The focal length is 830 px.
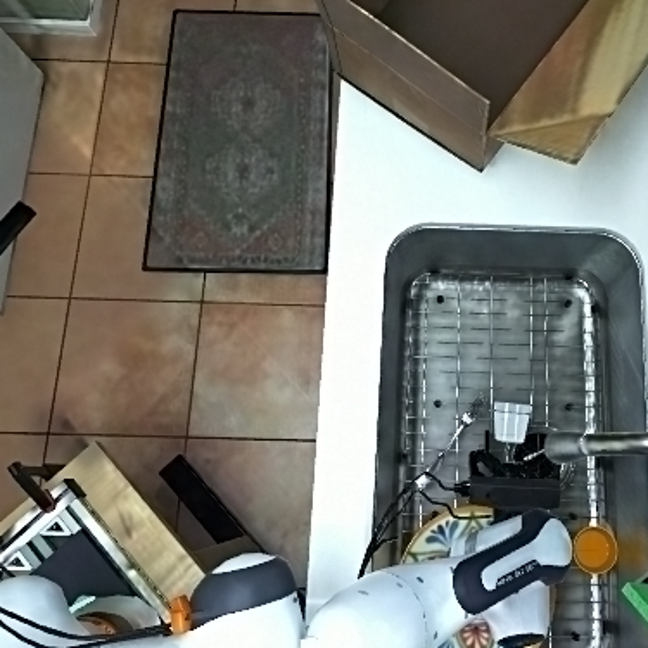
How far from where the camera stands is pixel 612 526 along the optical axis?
4.645 ft

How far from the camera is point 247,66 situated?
94.39 inches

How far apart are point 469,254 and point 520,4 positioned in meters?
0.452

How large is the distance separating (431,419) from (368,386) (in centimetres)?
26.0

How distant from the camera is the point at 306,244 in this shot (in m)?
2.281

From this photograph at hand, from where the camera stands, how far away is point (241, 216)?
2.316 metres

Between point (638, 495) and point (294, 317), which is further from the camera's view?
point (294, 317)

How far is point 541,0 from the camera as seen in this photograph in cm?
137.0

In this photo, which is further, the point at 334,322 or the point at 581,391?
the point at 581,391

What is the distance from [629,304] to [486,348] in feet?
0.939

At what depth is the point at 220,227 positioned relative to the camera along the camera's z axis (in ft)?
7.601

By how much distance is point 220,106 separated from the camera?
2.383m

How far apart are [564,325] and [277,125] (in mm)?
1169

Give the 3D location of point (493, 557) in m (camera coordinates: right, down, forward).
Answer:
(0.209, 0.284, 1.039)

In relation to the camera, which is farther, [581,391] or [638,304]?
[581,391]

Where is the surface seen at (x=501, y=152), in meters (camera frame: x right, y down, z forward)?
(0.293, -0.283, 1.335)

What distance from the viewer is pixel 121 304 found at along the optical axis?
7.590 ft
